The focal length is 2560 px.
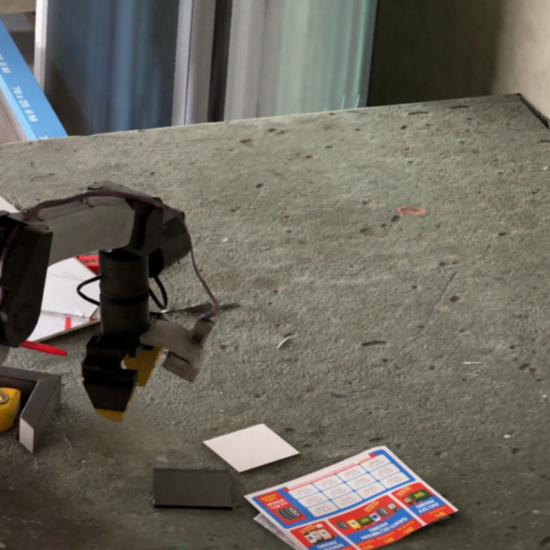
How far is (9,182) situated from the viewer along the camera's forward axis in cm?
376.3

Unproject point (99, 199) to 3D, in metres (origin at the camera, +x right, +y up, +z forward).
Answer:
(-0.195, 0.084, 2.845)

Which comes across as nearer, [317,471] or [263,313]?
[317,471]

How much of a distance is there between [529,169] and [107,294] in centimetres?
117.8

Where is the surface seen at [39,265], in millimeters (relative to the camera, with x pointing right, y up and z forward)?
(-248, 10, 2701)

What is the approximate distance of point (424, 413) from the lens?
10.726 ft

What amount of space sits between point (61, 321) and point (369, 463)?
50.3cm

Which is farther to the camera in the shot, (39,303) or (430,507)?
(430,507)

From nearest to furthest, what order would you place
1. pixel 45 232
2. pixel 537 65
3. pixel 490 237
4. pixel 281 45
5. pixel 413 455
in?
pixel 45 232 → pixel 413 455 → pixel 490 237 → pixel 537 65 → pixel 281 45

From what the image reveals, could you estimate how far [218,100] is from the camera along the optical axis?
14.275 ft

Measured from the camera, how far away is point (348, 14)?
4.209 meters

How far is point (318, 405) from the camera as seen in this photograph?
326.5cm

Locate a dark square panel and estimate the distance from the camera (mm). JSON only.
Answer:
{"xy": [213, 490], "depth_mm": 3059}

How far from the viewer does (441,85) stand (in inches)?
176.24

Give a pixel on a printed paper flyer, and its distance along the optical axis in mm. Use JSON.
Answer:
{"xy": [367, 502], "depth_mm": 3060}

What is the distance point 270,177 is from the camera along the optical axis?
3.849 meters

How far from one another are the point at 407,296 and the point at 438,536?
23.41 inches

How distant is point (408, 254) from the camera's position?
3660 mm

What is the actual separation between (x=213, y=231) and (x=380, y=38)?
1117 millimetres
